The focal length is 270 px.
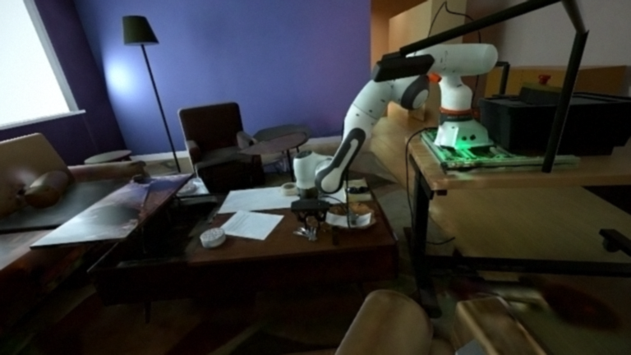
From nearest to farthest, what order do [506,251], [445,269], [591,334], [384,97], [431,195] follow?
[384,97] < [431,195] < [591,334] < [445,269] < [506,251]

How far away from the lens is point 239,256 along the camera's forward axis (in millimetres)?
1133

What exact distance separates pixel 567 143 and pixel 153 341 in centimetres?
190.4

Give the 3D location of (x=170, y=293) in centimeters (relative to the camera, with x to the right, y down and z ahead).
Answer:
(-63.5, 50.9, 118.6)

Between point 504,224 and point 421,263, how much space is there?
2.975 feet

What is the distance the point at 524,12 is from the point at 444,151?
0.65 metres

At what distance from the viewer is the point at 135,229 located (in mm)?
1128

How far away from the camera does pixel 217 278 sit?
1.16m

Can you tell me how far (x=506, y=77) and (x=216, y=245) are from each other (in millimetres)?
1574

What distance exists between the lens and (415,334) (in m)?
0.57

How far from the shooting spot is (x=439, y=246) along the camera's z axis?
1.69m

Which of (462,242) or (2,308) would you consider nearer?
(2,308)

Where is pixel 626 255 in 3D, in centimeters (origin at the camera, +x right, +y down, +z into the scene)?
(173.5, 43.8, 151.0)

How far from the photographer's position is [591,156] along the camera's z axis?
100.4cm

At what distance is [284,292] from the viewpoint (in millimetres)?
1460

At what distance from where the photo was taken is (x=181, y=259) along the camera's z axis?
144.3 cm

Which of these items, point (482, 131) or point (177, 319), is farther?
point (177, 319)
